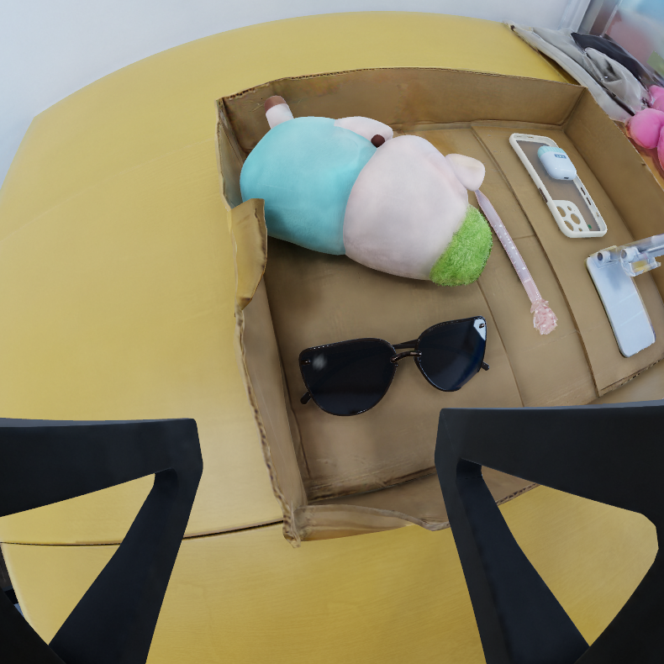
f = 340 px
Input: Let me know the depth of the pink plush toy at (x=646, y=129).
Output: I'd say 32.5 cm.
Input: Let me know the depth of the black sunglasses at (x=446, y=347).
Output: I'd say 22.7 cm.
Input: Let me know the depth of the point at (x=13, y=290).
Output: I'd say 28.3 cm.
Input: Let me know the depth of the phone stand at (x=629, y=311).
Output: I'd say 25.4 cm.
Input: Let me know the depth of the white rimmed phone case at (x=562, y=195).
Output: I'd say 30.3 cm.
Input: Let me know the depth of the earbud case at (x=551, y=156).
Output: I'd say 29.6 cm.
